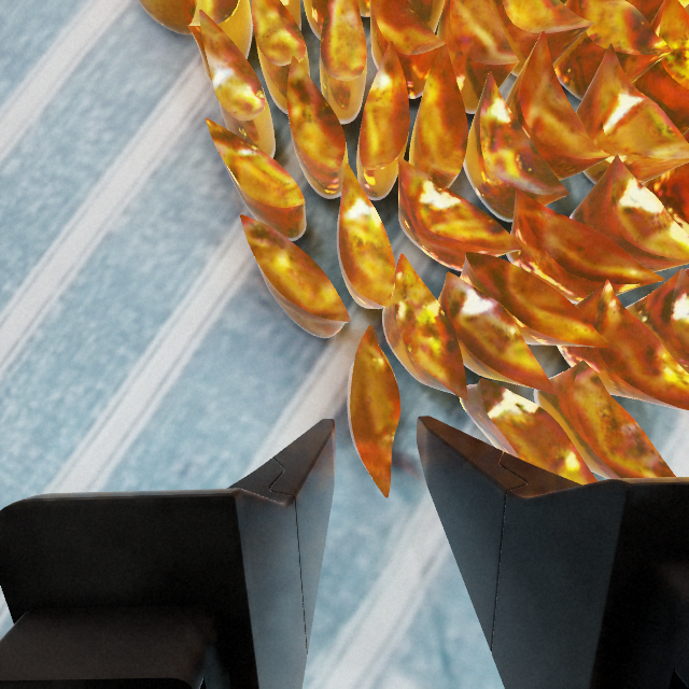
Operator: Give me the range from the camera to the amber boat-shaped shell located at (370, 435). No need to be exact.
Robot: 5 in
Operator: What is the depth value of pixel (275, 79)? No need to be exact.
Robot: 6 in
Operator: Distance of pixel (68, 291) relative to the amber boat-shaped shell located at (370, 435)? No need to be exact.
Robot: 7 in
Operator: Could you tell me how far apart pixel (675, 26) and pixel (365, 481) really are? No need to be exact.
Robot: 10 in
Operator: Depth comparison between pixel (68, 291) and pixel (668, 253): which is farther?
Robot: Pixel (68, 291)
